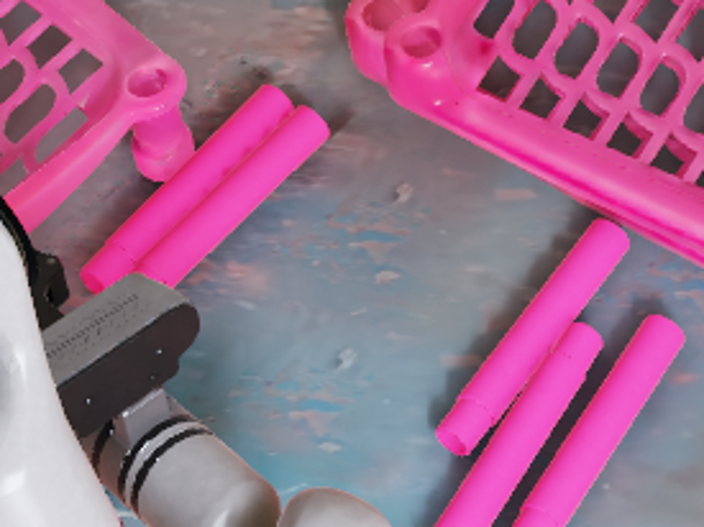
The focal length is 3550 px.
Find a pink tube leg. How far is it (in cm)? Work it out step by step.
Location: (582, 259)
Edges: (448, 447), (616, 225)
Span in pixels = √((616 - 448)² + (447 - 225)²) = 278 px
Actual span ≈ 16.6 cm
Distance = focal length × actual span / span in pixels = 3550 × 16.6 / 278 = 212.0 cm
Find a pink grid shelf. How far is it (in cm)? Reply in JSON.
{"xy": [431, 52], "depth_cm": 211.3}
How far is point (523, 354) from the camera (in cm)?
200.6
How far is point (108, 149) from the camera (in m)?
2.071
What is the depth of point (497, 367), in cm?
199.9
